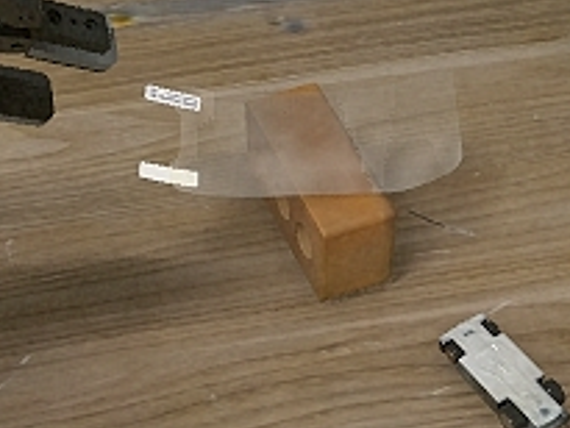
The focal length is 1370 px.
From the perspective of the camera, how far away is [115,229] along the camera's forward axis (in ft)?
2.365

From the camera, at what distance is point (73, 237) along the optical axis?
2.352 ft

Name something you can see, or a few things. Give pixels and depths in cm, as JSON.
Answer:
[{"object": "orange-brown brick", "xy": [365, 243], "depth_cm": 66.3}]

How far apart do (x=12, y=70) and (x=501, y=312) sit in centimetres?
27.6

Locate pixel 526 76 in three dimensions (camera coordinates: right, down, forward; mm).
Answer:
(140, -80, 798)

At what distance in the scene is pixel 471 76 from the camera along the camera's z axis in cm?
79.8

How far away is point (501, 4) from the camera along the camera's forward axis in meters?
0.840

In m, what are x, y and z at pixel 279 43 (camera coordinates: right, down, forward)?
(-0.003, -0.101, 0.817)

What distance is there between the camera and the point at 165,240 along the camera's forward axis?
0.716m

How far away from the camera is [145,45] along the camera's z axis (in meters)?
0.815

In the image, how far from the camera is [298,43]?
817 mm

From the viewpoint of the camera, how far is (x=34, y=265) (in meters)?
0.705
